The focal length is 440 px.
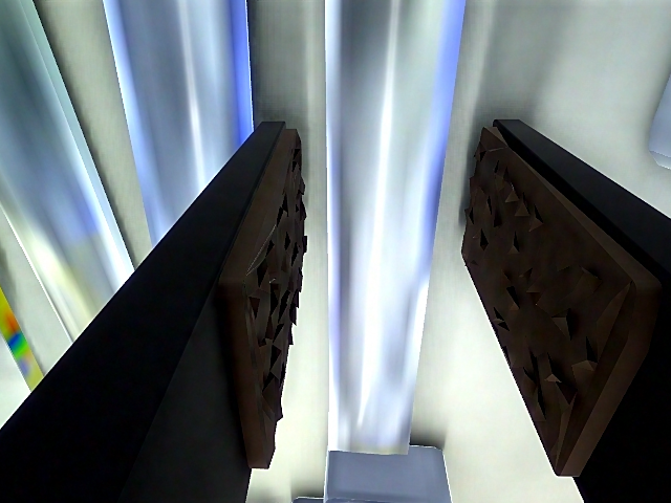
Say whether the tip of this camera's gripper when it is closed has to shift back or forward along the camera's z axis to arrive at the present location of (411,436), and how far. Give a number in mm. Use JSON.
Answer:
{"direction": "forward", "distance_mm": 41}

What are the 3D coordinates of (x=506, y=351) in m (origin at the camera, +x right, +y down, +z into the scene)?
(0.023, 0.013, 0.060)

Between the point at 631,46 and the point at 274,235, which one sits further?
the point at 631,46

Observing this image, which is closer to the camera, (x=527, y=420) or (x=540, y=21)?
(x=540, y=21)

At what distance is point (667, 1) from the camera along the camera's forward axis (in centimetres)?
6.6

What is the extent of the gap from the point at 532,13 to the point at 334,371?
0.08m

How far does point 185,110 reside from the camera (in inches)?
2.71

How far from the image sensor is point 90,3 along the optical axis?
0.228 feet

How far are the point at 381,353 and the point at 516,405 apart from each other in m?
0.04

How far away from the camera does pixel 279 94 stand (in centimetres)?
7.5

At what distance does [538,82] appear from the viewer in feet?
0.24

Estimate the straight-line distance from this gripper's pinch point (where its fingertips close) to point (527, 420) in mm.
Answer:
76

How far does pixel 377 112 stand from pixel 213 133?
2.7 cm

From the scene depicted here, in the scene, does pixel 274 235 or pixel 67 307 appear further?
pixel 67 307

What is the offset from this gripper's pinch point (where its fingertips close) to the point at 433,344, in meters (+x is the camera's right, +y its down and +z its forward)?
(0.014, 0.031, 0.024)

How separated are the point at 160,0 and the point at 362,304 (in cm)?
6.1

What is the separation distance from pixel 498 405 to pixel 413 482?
2.9 centimetres

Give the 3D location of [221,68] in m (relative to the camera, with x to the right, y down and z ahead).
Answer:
(-0.017, -0.028, 0.067)

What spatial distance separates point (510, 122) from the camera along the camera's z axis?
7.0 cm

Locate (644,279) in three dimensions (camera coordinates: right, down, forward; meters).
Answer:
(0.024, 0.002, 0.034)

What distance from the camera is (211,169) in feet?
0.24

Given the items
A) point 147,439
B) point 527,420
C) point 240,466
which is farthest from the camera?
point 527,420

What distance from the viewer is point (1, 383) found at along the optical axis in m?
0.11

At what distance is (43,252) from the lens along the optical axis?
8.6 centimetres

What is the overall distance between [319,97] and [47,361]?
0.318 feet

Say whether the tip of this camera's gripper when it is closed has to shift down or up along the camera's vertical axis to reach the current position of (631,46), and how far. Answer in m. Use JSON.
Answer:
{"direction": "up", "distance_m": 0.022}

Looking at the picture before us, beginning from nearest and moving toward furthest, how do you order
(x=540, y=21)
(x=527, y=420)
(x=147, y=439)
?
(x=147, y=439)
(x=540, y=21)
(x=527, y=420)
